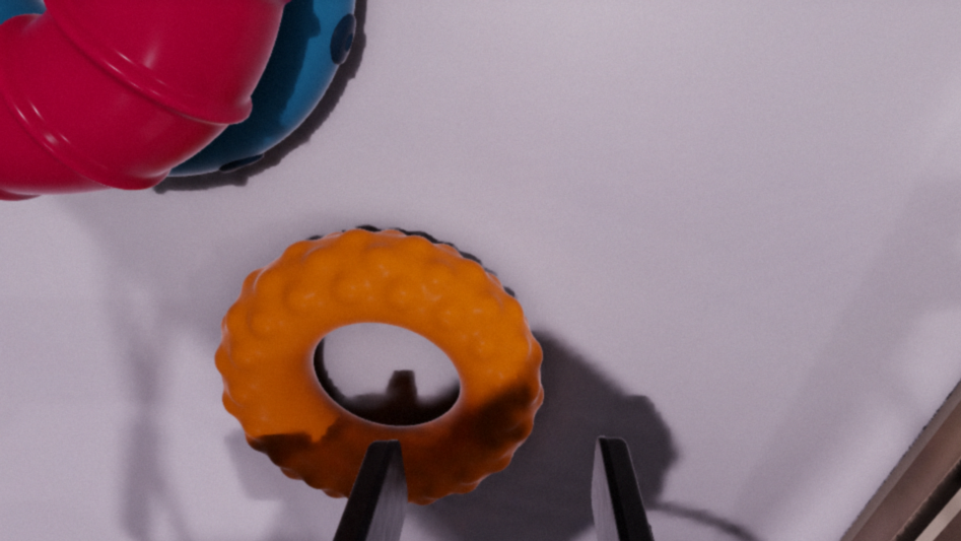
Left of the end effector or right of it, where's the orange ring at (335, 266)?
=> left
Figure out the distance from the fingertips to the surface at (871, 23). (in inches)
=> approx. 5.1 inches
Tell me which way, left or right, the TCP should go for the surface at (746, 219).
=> right
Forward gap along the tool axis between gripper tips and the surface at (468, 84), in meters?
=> approx. 0.039 meters
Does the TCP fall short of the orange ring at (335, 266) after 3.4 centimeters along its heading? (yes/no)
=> no
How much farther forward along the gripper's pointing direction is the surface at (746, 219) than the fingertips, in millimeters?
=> approx. 40 millimeters
